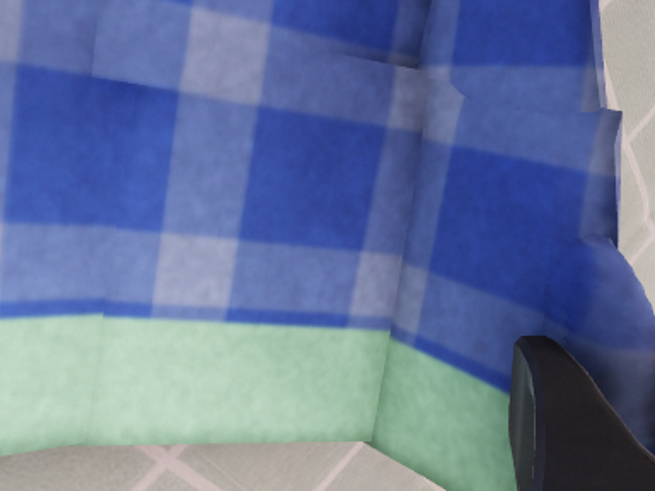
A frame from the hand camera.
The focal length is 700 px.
Question: How far off is the point at column 2, row 251 from whoever took this picture? A rough figure will do.
Answer: It's 0.12 m away.

Question: Relative to the camera, is the point at column 497, row 259 farther off than the point at column 384, row 268? (Y/N)
Answer: N.

Question: how far away is the point at column 461, row 236 from the point at column 72, row 317
A rough figure will do.
Answer: Roughly 0.07 m.

Question: How far away from the viewer does the point at column 113, row 137 sit? A rough figure will do.
Answer: Close to 0.12 m.

Question: Tell me if the point at column 72, row 317 is nearer to the camera than 0.32 m. (Y/N)
Answer: Y.

Question: Length of the straight line joining the point at column 2, row 251 and the point at column 497, row 259? A rough figure will do.
Answer: roughly 0.08 m

